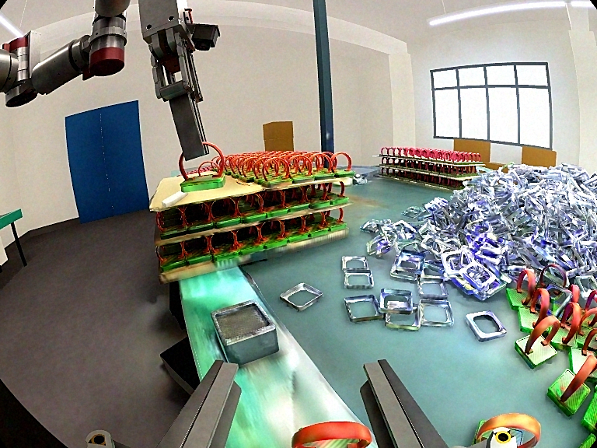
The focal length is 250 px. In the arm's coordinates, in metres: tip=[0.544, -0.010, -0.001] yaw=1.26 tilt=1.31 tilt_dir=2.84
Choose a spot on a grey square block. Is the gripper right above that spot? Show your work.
Grey square block: pixel (249, 320)
Going straight down, the gripper lands at: (305, 428)
Error right in the image ~ -0.054 m
Error up in the image ~ 0.112 m
Image right, in the arm's axes = (cos(yaw), sin(yaw)) = (cos(1.26), sin(1.26)) = (0.306, 0.952)
Image up, in the arm's axes = (-sin(yaw), cos(yaw)) = (-0.952, 0.306)
Move = error right * image right + error up * image up = -0.054 * (0.306, 0.952) + 0.112 * (-0.952, 0.306) = (-0.123, -0.017) m
Target = tip + move = (0.544, -0.010) + (-0.123, -0.017) = (0.421, -0.027) m
Length of the move = sqrt((-0.123)**2 + (-0.017)**2) = 0.124 m
Lined up (within 0.02 m)? 0.124 >= 0.02, so no
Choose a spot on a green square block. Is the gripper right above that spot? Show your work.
Green square block: pixel (200, 183)
Going straight down, the gripper lands at: (305, 428)
Error right in the image ~ -0.094 m
Error up in the image ~ 0.153 m
Image right, in the arm's axes = (cos(yaw), sin(yaw)) = (cos(1.26), sin(1.26)) = (0.306, 0.952)
Image up, in the arm's axes = (-sin(yaw), cos(yaw)) = (-0.952, 0.306)
Move = error right * image right + error up * image up = -0.094 * (0.306, 0.952) + 0.153 * (-0.952, 0.306) = (-0.174, -0.043) m
Target = tip + move = (0.544, -0.010) + (-0.174, -0.043) = (0.370, -0.053) m
Length of the move = sqrt((-0.174)**2 + (-0.043)**2) = 0.179 m
Lined up (within 0.02 m)? 0.179 >= 0.02, so no
